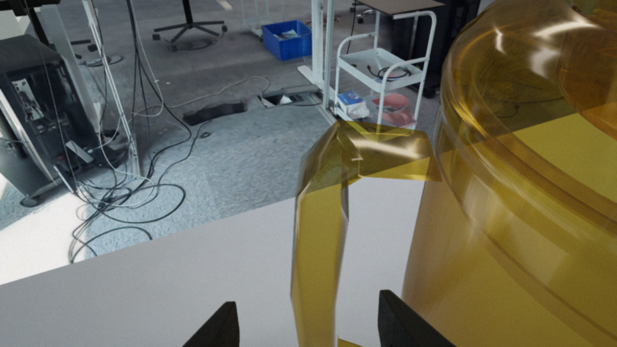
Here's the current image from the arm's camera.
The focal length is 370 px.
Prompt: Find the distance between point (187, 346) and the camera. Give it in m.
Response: Somewhere near 0.081m.

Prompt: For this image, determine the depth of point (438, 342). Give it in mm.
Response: The depth is 75mm.

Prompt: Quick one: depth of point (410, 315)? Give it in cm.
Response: I'd estimate 8.8cm.

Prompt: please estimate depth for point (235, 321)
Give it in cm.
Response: That's 10.7cm.

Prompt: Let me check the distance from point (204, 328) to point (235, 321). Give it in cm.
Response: Close to 1.8cm.

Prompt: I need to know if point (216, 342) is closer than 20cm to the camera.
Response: yes

